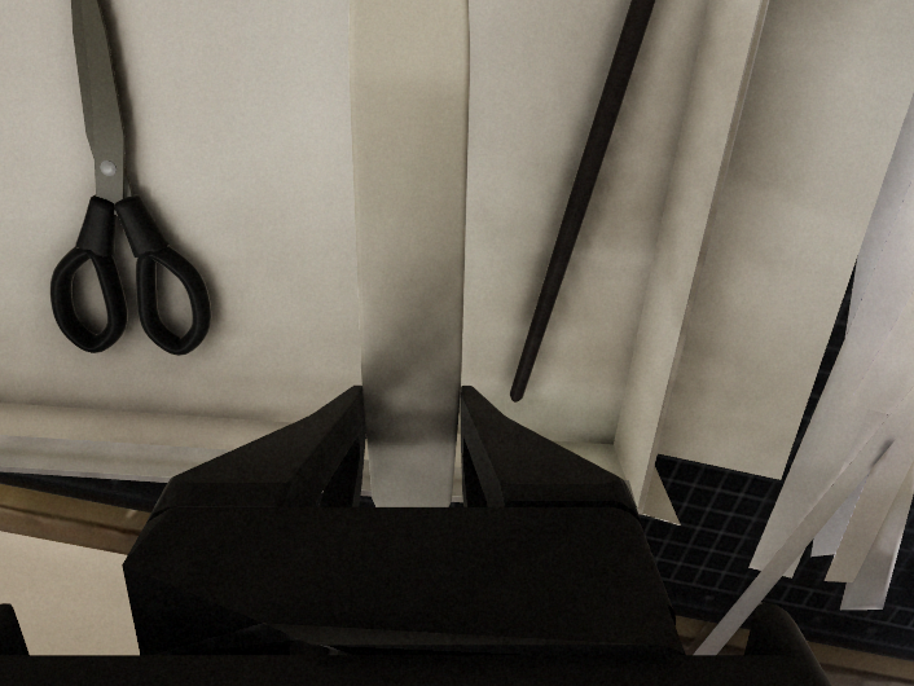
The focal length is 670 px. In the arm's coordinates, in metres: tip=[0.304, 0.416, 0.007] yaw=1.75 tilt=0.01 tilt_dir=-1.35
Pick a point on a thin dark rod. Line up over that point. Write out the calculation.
Thin dark rod: pixel (549, 294)
Where the gripper would land: (421, 303)
Gap right in the picture ~ 0.043 m
Gap up in the picture ~ 0.006 m
Picture right, in the arm's axes = (cos(yaw), sin(yaw)) = (cos(1.75), sin(1.75)) = (-0.178, 0.984)
Picture up, in the arm's axes = (-sin(yaw), cos(yaw)) = (-0.984, -0.178)
Move = gap right * picture right + gap up * picture up = 0.043 * (-0.178, 0.984) + 0.006 * (-0.984, -0.178) = (-0.014, 0.041) m
Target = tip + move = (0.304, 0.416) + (-0.014, 0.041) = (0.290, 0.457) m
Length of the move = sqrt((-0.014)**2 + 0.041**2) = 0.043 m
Lined up before the move (within 0.02 m)? 0.043 >= 0.02, so no
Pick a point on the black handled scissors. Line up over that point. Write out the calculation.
Black handled scissors: pixel (110, 190)
Where the gripper would land: (421, 303)
Gap right in the picture ~ -0.098 m
Gap up in the picture ~ 0.041 m
Picture right, in the arm's axes = (cos(yaw), sin(yaw)) = (cos(1.75), sin(1.75)) = (-0.178, 0.984)
Picture up, in the arm's axes = (-sin(yaw), cos(yaw)) = (-0.984, -0.178)
Move = gap right * picture right + gap up * picture up = -0.098 * (-0.178, 0.984) + 0.041 * (-0.984, -0.178) = (-0.023, -0.104) m
Target = tip + move = (0.304, 0.416) + (-0.023, -0.104) = (0.281, 0.312) m
Length of the move = sqrt((-0.023)**2 + (-0.104)**2) = 0.107 m
Lined up before the move (within 0.02 m)? 0.107 >= 0.02, so no
